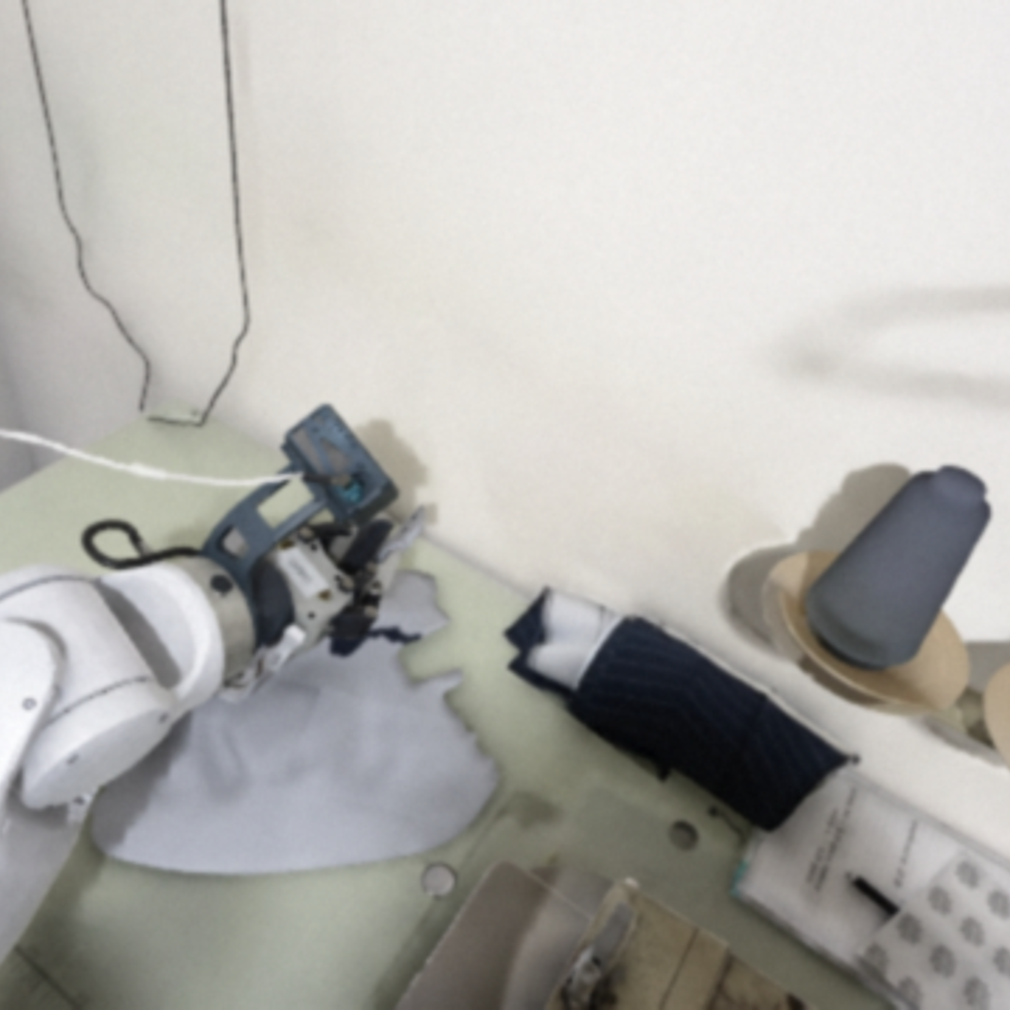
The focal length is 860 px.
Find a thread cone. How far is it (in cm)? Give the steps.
Location: (873, 587)
Endpoints: (831, 656), (984, 487)
Size in pixels = sqrt((984 - 831)**2 + (656 - 487)**2) = 228 px
Actual size ~ 13.5 cm
Distance = focal length * actual size / size in pixels = 860 * 13.5 / 228 = 50.9 cm
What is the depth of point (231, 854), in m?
0.64
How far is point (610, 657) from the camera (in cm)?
76.2
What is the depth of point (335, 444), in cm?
47.8
